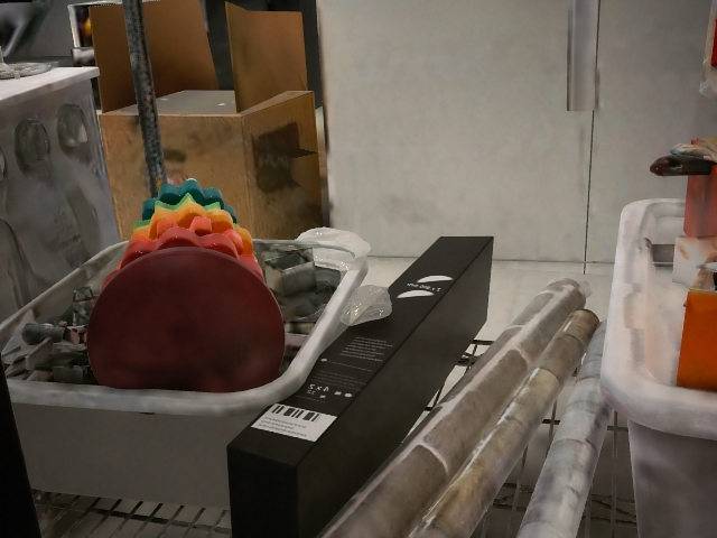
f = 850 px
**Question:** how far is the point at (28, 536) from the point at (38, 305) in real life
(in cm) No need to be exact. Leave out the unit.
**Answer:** 72

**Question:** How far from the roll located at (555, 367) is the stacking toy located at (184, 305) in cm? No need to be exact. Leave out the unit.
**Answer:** 37

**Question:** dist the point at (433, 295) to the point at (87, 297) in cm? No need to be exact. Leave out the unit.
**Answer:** 33

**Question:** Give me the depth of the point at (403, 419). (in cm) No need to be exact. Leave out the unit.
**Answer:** 79

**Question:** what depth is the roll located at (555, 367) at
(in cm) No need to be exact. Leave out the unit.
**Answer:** 82

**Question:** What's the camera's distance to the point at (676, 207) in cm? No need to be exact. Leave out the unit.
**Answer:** 88

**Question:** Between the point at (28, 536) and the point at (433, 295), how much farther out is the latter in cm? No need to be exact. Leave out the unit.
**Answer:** 68

